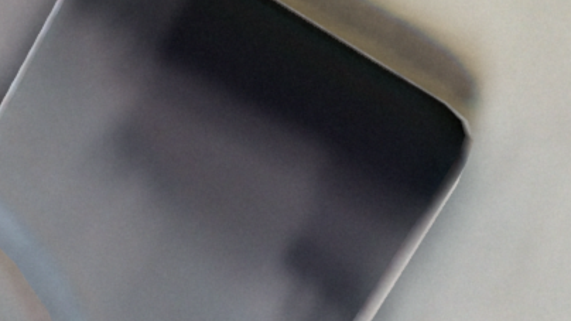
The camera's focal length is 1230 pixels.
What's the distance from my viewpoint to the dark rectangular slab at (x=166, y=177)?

~17.0 cm

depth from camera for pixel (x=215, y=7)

~18.2 cm

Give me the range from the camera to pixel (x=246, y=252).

~16.6 cm

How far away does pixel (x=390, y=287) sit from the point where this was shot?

~17.2 cm

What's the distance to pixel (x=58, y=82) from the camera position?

~17.5 cm

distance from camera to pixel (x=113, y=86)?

~17.5 cm

